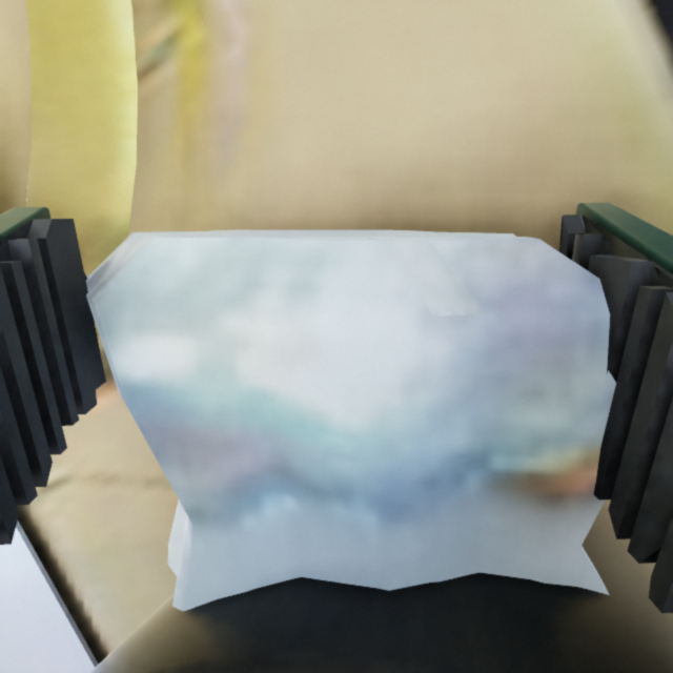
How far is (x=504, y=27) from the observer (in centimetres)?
9.2

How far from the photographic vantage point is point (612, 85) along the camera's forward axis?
89 millimetres

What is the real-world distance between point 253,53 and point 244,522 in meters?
0.078

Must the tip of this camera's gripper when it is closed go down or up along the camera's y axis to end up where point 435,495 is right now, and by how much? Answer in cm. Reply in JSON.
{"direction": "down", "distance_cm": 2.1}

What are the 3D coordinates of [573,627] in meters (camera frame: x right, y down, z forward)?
(0.022, 0.027, 0.056)

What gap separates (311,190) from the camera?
10.5 cm

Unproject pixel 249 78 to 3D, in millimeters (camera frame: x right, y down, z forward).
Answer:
(-15, -45, 104)

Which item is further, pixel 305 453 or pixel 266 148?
pixel 266 148

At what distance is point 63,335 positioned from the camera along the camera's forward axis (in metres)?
0.070

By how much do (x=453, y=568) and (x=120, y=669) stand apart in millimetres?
36

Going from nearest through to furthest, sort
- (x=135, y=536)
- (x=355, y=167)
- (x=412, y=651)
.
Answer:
(x=412, y=651) → (x=355, y=167) → (x=135, y=536)

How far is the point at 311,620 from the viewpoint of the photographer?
0.057 meters

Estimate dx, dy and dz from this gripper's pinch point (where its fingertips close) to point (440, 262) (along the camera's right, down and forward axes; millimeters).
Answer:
(13, -3, -17)

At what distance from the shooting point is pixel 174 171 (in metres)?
0.111

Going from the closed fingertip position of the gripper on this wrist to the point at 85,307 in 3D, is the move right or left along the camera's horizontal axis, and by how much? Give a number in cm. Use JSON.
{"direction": "left", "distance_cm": 2.9}

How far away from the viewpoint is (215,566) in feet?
0.223

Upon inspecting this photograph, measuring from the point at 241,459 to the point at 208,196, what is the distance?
0.201ft

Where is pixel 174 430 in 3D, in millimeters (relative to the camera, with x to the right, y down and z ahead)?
(-18, 10, 66)

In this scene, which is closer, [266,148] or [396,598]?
[396,598]

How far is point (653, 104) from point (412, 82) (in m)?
0.036

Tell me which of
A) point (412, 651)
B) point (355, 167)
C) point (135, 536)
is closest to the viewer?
point (412, 651)

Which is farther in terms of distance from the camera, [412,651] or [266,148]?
[266,148]

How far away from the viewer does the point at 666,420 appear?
49mm

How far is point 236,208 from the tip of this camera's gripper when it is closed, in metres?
0.040

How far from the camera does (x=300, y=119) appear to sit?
103 millimetres
